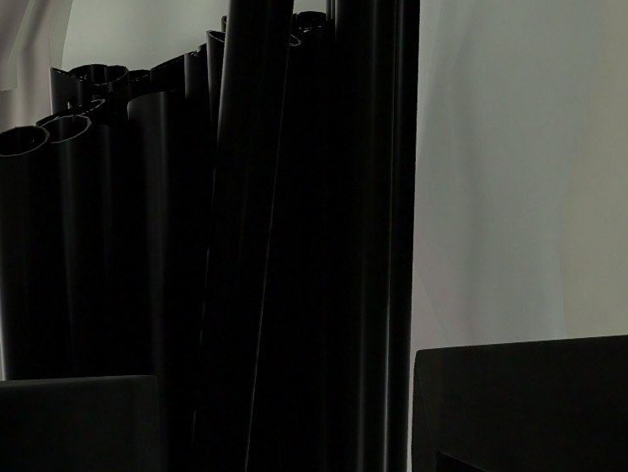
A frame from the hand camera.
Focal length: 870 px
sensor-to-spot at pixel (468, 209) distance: 15.6 cm.
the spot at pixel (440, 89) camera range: 14.1 cm.
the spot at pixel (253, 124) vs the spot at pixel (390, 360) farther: The spot at pixel (390, 360).
